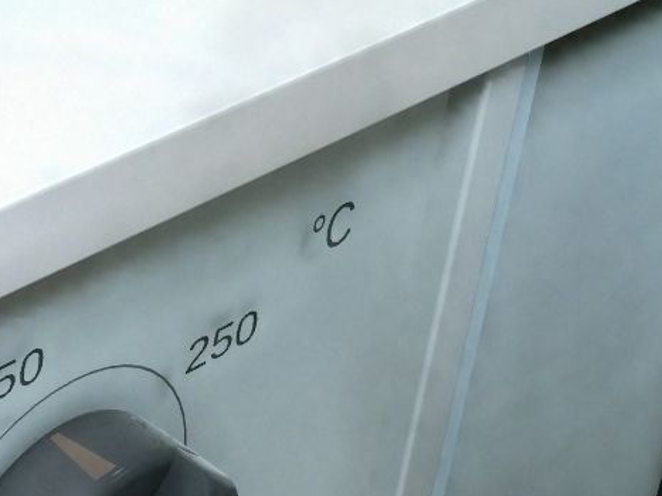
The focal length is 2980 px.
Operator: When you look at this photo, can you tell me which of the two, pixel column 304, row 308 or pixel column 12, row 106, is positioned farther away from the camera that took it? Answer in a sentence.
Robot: Pixel column 304, row 308 lies farther out.
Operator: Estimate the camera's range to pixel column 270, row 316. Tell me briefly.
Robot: Estimated at 0.399 m.
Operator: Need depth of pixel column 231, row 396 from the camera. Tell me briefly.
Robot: Approximately 0.401 m.
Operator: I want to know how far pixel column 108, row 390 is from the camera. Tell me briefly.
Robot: Estimated at 0.375 m.
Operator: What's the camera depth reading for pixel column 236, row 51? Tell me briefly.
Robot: Around 0.361 m.
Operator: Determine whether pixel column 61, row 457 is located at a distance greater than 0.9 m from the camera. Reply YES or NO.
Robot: NO.
